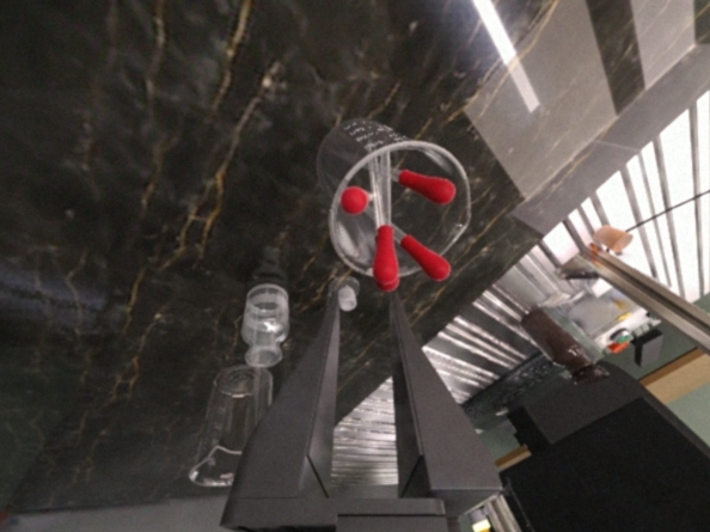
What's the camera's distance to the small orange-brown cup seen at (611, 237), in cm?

Close to 33.8 cm.

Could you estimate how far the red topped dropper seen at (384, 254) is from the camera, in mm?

About 141 mm from the camera.

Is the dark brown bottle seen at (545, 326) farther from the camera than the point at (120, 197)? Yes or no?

yes

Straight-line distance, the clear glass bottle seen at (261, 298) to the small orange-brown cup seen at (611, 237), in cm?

About 45.9 cm.

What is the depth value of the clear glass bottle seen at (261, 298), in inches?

It's about 10.6 in away.

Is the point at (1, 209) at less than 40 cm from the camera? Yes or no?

yes

